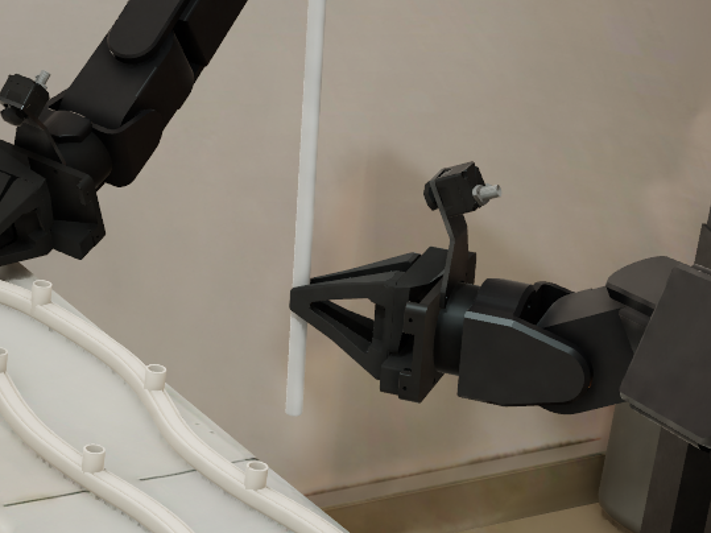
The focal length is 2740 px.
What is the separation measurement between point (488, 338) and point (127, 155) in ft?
1.71

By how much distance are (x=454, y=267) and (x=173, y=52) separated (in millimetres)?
508

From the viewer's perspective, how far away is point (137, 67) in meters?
2.08

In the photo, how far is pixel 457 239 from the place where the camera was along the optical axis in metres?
1.65

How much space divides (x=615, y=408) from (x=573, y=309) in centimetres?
173.1

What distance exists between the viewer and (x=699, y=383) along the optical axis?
1391 mm

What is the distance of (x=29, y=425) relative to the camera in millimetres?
1803

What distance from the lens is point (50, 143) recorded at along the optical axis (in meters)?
2.01

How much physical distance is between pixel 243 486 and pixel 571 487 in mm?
1681

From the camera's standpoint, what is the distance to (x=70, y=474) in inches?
69.49

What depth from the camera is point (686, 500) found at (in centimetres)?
201.2

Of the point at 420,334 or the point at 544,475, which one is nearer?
the point at 420,334

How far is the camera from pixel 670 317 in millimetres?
1460

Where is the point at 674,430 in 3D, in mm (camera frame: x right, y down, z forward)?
(165, 85, 1416)

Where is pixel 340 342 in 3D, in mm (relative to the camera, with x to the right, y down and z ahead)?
(-9, 47, 1690)

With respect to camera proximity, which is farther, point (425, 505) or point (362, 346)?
point (425, 505)

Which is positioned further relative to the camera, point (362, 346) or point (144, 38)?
point (144, 38)

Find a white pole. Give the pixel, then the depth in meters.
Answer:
(300, 250), 1.690 meters
